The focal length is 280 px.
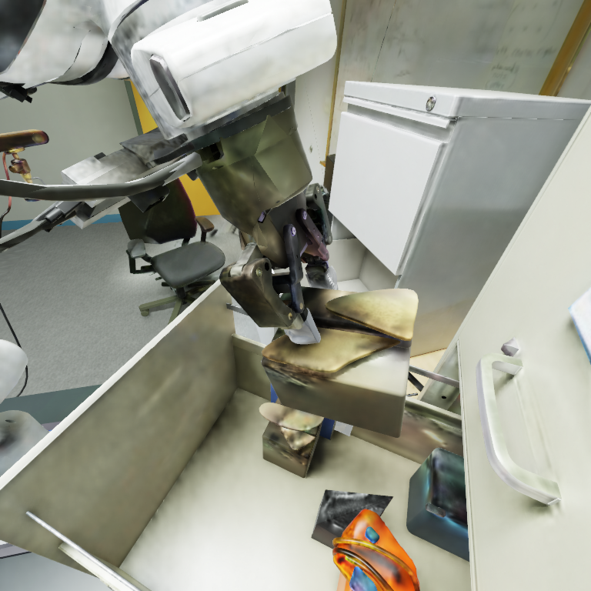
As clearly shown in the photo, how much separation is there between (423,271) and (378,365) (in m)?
0.49

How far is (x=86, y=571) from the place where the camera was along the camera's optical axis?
336 mm

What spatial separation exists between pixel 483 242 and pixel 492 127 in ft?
0.87

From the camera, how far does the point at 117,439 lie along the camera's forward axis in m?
0.32

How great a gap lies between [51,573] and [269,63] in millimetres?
980

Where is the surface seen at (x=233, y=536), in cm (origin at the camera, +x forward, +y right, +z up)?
(42.9, -9.4, -36.8)

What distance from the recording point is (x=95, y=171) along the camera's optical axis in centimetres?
16.3

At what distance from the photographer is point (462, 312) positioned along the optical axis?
829mm

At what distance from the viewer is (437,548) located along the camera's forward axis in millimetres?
433

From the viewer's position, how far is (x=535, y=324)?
0.662 feet

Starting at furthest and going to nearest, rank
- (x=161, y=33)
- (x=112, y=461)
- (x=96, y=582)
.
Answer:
(x=96, y=582)
(x=112, y=461)
(x=161, y=33)

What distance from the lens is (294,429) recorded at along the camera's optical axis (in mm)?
442

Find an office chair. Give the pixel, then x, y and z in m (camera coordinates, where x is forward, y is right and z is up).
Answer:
(175, 268), at (1.968, -0.837, 0.186)

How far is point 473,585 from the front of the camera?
0.19 metres

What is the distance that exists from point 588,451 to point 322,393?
0.17 meters

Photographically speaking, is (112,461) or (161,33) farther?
(112,461)

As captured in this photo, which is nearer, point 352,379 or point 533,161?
point 352,379

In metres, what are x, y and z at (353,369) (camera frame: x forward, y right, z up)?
(0.238, 0.049, -0.063)
